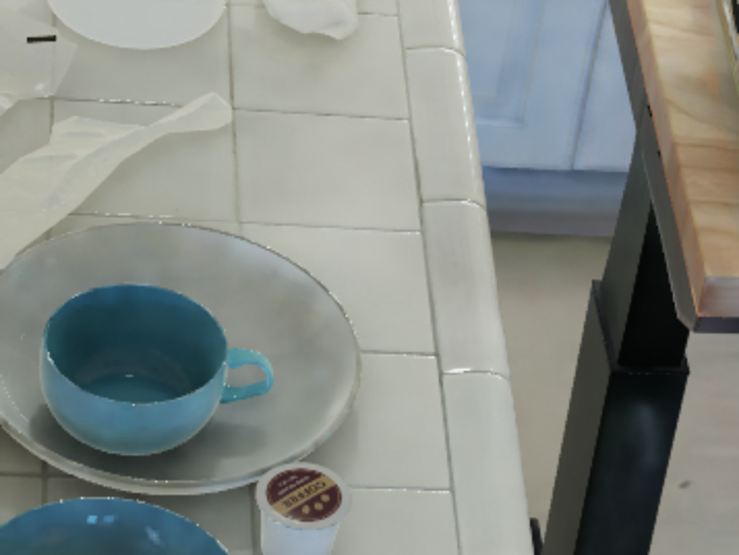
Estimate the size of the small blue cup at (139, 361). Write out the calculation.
Actual size ≈ 10.6 cm
Edges: (54, 413), (214, 317)
Size in the image = √((214 - 54)² + (413 - 317)²) = 187 px
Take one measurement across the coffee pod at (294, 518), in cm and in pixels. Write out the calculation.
Actual size ≈ 4.4 cm
Edges: (260, 518), (343, 518)
Size in the image = 343 - 260 = 83 px
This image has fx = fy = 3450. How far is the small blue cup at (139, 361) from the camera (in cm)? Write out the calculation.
Distance = focal length × actual size / size in the image = 3450 × 10.6 / 187 = 195.6 cm
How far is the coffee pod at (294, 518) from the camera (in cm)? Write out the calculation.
Distance = focal length × actual size / size in the image = 3450 × 4.4 / 83 = 182.9 cm
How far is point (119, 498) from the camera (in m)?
1.801
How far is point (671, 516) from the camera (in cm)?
326.9
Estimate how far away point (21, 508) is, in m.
1.850
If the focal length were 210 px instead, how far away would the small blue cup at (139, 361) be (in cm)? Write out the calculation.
Distance = focal length × actual size / size in the image = 210 × 10.6 / 187 = 11.9 cm
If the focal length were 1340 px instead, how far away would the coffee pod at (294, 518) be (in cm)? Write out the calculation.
Distance = focal length × actual size / size in the image = 1340 × 4.4 / 83 = 71.0 cm
